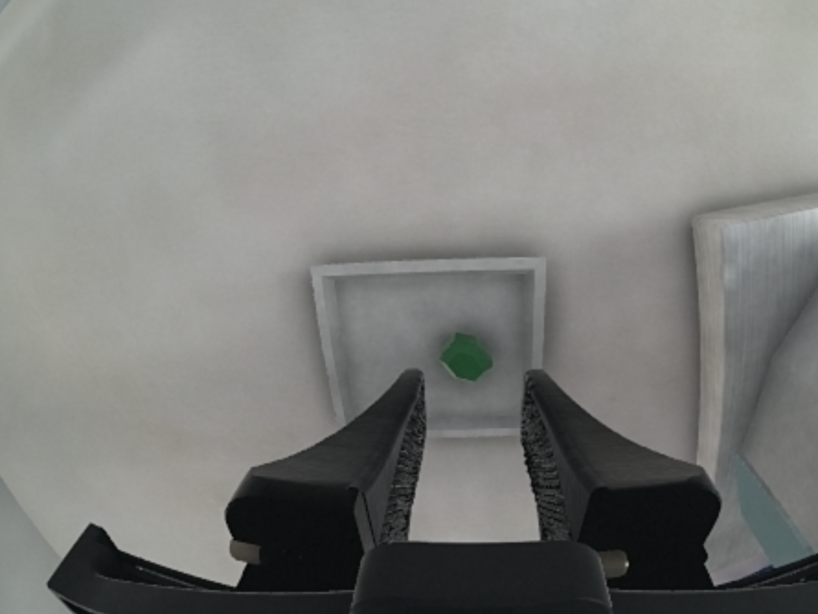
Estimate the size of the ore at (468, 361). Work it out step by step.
Physical size ~ 1.7 cm
Opposite edges: (448, 341), (483, 375)
Size in pixels = sqrt((483 - 448)**2 + (375 - 341)**2) = 49 px
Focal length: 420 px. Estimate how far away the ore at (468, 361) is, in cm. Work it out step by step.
Distance from the camera = focal length * physical size / size in pixels = 420 * 1.7 / 49 = 14.6 cm
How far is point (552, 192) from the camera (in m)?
0.14
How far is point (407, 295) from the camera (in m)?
0.15
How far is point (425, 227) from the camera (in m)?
0.15
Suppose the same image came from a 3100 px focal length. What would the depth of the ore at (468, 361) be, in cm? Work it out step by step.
Distance from the camera = focal length * physical size / size in pixels = 3100 * 1.7 / 49 = 107.6 cm
